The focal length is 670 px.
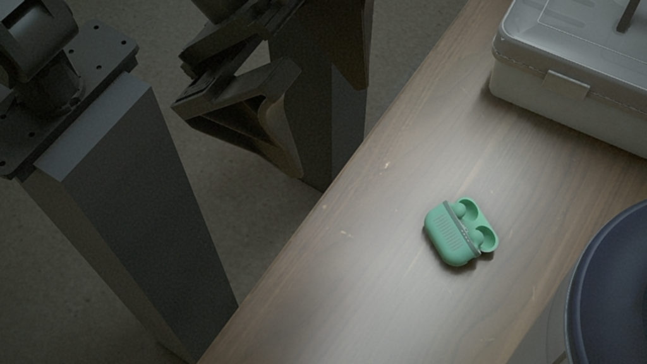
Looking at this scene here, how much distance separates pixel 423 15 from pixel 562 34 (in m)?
1.33

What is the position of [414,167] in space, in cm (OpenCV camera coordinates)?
(9.1, -1.5, 66.9)

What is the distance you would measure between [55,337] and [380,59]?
1.07 m

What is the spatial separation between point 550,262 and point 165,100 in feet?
4.42

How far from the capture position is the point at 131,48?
725 millimetres

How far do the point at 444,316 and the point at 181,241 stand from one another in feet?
1.66

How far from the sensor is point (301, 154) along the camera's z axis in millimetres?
1531

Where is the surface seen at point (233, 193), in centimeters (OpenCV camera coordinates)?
(-22.0, 2.9, 164.0)

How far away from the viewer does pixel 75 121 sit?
0.70m

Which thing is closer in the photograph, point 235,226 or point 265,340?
point 265,340

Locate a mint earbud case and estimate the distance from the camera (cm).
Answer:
(436,218), 61.7 cm

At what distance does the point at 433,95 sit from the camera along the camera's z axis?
711mm

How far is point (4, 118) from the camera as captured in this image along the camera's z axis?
68.9 centimetres

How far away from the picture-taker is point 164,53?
1850 mm

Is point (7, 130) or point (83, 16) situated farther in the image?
point (83, 16)

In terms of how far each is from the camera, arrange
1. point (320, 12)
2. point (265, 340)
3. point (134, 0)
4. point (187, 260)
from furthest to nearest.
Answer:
point (134, 0) > point (187, 260) > point (265, 340) > point (320, 12)

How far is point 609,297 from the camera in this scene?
1.052ft

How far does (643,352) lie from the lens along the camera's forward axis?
1.005 feet
